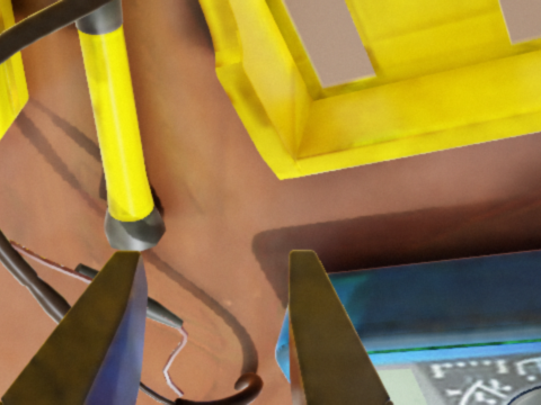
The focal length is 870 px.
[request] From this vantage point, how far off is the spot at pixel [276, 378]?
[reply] 9.2 in
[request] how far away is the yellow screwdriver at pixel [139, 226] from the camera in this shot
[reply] 7.4 in
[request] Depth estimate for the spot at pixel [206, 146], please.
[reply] 7.1 in
